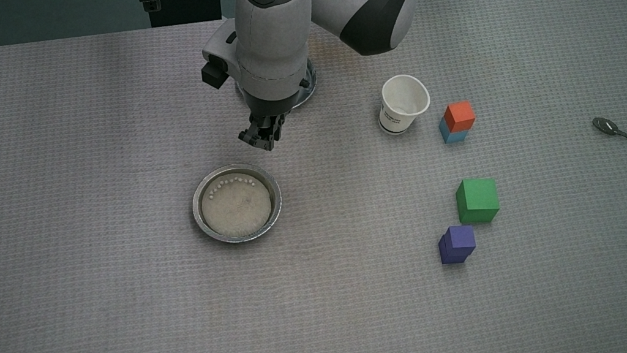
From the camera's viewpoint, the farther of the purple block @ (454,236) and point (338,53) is point (338,53).
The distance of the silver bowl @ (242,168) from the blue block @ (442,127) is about 34.4 centimetres.
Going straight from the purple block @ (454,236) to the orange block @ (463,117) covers 21.2 centimetres.
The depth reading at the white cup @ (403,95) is 122.2 centimetres.
